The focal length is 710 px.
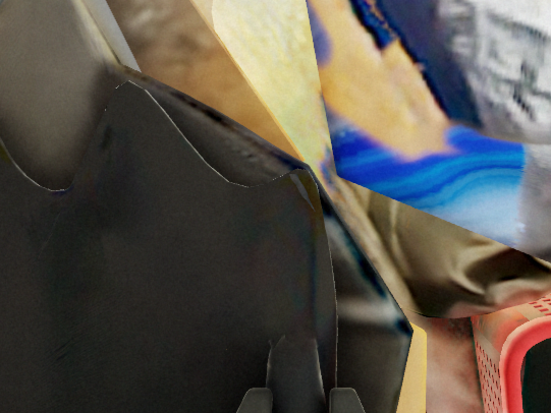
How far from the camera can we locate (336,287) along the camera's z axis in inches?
5.11

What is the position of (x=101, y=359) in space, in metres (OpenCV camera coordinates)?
(-0.034, 0.030, 0.144)

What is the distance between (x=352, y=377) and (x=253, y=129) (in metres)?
0.094

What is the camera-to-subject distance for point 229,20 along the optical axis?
25.87 inches

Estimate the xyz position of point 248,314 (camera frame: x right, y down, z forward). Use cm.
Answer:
(-0.5, 1.9, 12.6)

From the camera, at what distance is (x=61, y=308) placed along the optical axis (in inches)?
5.80

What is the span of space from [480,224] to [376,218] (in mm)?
282

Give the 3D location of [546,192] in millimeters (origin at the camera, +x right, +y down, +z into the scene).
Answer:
(134, -7, 343)

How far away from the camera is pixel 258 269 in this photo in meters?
0.130

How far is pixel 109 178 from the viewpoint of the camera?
149 mm

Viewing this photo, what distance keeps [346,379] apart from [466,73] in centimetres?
21.9

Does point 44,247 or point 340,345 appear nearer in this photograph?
point 340,345

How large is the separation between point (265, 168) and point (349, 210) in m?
0.519

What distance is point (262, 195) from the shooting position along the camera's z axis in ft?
0.444

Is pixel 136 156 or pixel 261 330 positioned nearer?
pixel 261 330

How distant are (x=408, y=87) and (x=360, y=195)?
319 mm

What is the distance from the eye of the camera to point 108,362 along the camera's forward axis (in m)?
0.143

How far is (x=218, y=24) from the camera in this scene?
67.3 centimetres

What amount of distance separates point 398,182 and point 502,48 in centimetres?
8.3

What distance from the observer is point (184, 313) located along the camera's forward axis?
0.135 metres
